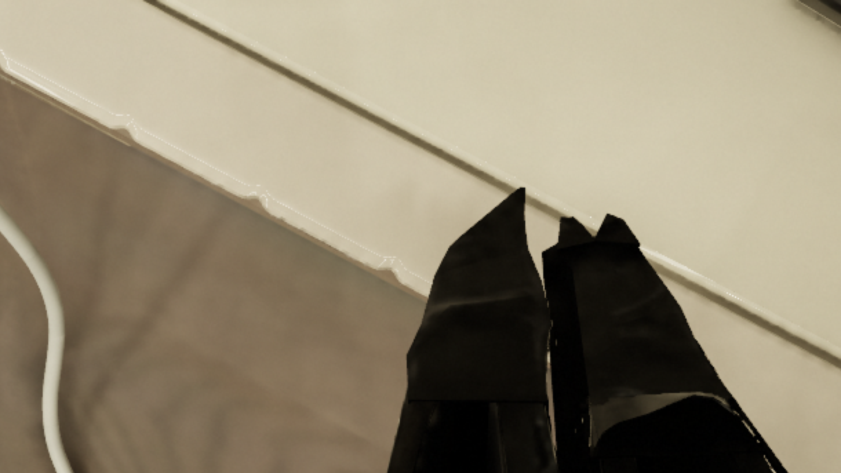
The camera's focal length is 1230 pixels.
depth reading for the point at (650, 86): 6.5 in
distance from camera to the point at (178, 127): 6.7 in
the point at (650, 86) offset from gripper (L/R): right 0.8 in
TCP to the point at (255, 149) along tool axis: 1.9 in
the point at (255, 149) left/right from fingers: left 1.3 in
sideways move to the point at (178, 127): left 1.7 in
